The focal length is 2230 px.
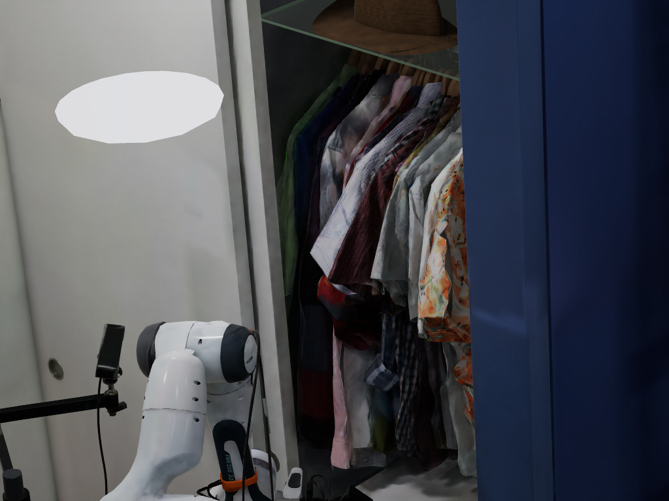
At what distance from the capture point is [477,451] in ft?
12.813

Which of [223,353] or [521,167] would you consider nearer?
[521,167]

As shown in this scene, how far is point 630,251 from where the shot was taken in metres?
3.838

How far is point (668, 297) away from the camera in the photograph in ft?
12.999

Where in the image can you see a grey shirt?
[392, 254]

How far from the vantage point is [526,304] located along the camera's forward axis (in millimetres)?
3680

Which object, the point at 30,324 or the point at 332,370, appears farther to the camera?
the point at 30,324

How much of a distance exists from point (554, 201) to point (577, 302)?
21.6 cm

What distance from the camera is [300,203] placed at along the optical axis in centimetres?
439.9

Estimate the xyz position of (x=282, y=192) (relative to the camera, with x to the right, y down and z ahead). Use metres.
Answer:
(-0.102, -0.115, 4.394)

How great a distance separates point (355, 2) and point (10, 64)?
0.879 meters

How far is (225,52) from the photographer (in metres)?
4.183

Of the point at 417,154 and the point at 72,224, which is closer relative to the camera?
the point at 417,154

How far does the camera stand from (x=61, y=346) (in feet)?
16.241

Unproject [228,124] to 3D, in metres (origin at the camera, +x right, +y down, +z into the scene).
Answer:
(-0.202, -0.239, 4.242)

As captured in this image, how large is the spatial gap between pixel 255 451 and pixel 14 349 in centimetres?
93.8

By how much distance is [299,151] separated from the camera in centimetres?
437.5

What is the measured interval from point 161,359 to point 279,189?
639 millimetres
